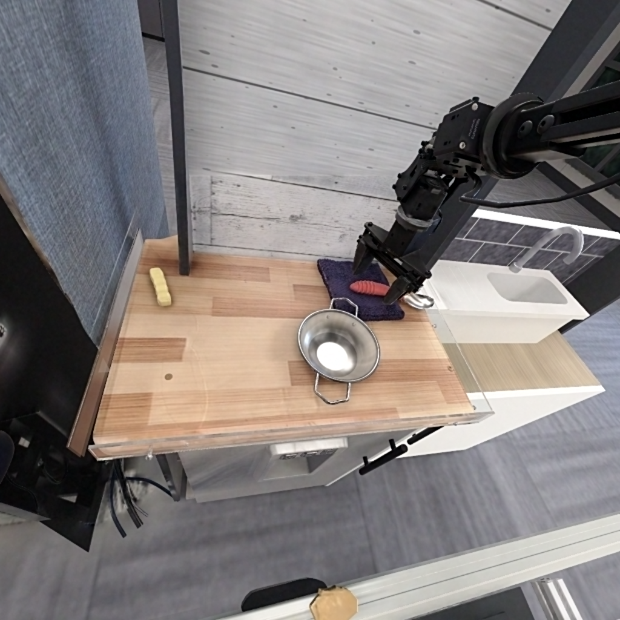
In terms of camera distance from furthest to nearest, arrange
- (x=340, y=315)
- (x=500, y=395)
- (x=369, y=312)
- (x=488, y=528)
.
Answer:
(x=488, y=528) → (x=500, y=395) → (x=369, y=312) → (x=340, y=315)

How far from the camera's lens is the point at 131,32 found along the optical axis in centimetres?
37.7

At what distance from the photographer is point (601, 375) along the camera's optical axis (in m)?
1.39

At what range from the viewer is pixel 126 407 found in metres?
0.27

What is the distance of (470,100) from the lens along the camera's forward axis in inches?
7.49

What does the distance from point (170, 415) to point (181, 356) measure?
61 mm

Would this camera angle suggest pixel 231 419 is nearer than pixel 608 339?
Yes

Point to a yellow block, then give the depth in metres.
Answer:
(155,275), 0.352 metres

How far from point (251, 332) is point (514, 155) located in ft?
0.93

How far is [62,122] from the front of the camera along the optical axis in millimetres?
229

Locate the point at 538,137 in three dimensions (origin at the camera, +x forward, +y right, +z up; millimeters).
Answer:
(163, 126, 95)

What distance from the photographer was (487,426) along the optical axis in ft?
2.33

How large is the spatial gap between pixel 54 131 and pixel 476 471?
1209mm

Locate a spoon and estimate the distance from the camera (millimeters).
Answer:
[376,290], 415 millimeters

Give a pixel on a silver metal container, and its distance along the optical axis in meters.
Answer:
(336, 340), 0.368 meters

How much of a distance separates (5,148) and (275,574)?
2.829 ft

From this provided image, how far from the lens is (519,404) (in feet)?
1.93

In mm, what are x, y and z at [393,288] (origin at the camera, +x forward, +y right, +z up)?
(349, 99, 25)

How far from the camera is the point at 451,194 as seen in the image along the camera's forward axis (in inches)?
11.12

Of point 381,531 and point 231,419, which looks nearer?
point 231,419
